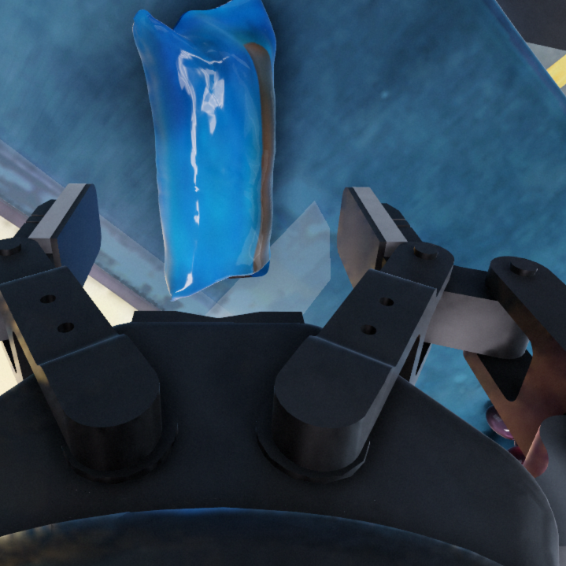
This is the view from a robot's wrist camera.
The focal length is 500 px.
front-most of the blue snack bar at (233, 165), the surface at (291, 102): blue snack bar at (233, 165)
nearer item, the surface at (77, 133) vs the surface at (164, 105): surface at (164, 105)
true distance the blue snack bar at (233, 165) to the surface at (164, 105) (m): 0.031
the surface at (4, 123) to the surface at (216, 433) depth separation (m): 0.122
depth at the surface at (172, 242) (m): 0.192
